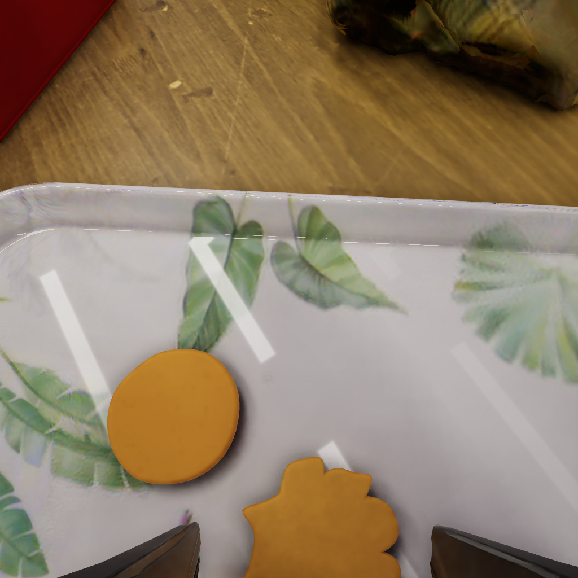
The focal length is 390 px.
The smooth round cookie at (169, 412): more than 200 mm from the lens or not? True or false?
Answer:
False
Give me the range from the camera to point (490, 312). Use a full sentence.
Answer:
Relative to the camera, point (490, 312) sits at a depth of 148 mm.
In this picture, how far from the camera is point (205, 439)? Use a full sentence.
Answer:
The range from the camera to point (205, 439) is 125 mm.
